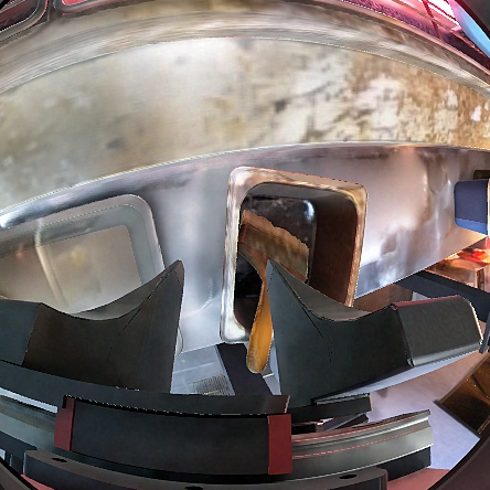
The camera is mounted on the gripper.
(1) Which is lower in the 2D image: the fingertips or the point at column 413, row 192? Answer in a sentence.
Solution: In the 2D image, the fingertips appear lower than the point at column 413, row 192.
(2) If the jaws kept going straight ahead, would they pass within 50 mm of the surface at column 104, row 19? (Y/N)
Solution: N
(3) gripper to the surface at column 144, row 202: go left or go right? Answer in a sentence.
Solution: To bring the tool in line with the surface at column 144, row 202, nudge it left.
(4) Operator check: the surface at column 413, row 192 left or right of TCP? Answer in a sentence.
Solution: The side of the gripper that the surface at column 413, row 192 is on is the right.
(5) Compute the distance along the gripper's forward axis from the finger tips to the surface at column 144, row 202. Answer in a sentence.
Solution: The approach depth from the fingertips to the surface at column 144, row 202 is about 134 mm.
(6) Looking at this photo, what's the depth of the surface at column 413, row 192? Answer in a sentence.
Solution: From the viewpoint of this photo, the surface at column 413, row 192 is 397 mm away.
